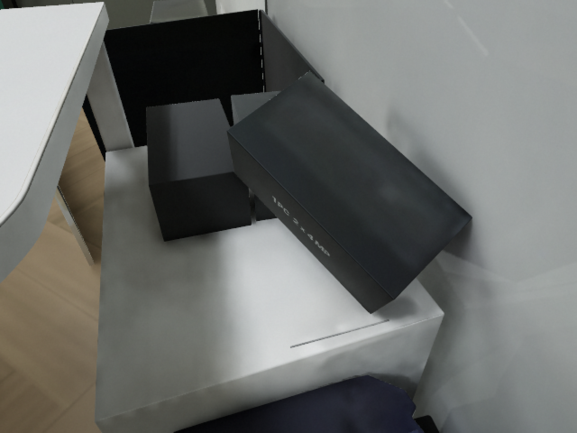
[request] Give me the depth of the tilted black box at (x=402, y=212). In millimeters, please. Leave out the unit.
[reply] 327
[request] Out of pixel (x=126, y=299) and pixel (x=419, y=408), which one is the farther away?
[reply] pixel (x=419, y=408)
[request] Is pixel (x=41, y=374) further away from the camera than pixel (x=393, y=94)? Yes or no?
[reply] Yes.
[request] If you measured from the camera, how much farther would pixel (x=205, y=270) be than pixel (x=267, y=161), in millimeters? Leave out the unit.
[reply] 77
[request] Looking at this photo, what's the depth of pixel (x=184, y=252), in millimeters? Leave out the unit.
[reply] 438
[request] So how far is pixel (x=267, y=161) from the tilted black box at (x=402, y=212), in millimeters? Leave out the unit.
[reply] 120
